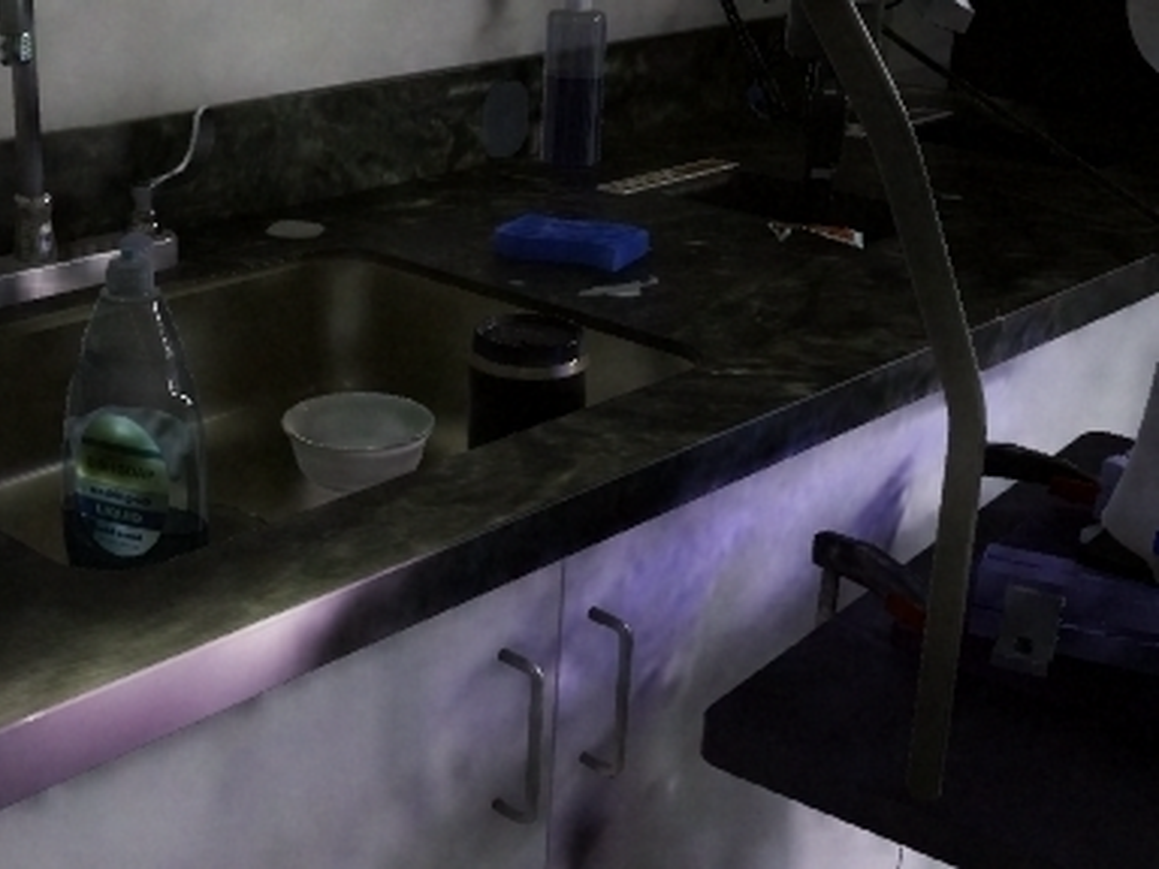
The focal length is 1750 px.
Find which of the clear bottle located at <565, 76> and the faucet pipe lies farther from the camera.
the clear bottle
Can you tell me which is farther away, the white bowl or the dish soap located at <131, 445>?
the white bowl
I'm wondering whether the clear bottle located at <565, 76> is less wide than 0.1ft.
no
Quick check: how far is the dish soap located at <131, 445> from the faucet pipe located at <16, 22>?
about 1ft
